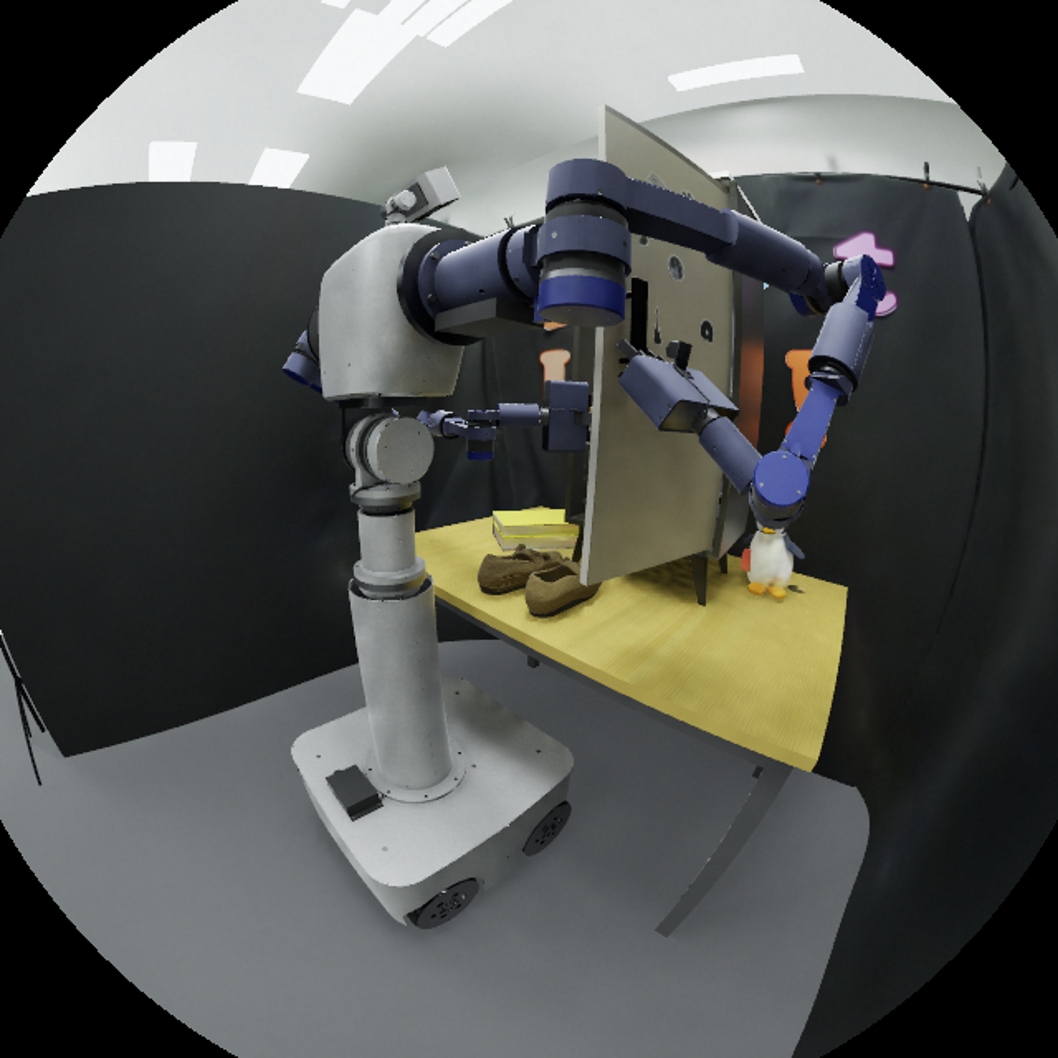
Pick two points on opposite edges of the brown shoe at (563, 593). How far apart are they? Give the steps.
Actual size ≈ 9.2 cm
Edge pixels: (551, 568), (570, 608)
Apparent size = sqrt((570 - 551)^2 + (608 - 568)^2) = 44 px
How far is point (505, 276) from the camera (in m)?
0.381
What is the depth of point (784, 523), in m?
0.356
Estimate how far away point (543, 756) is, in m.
0.938
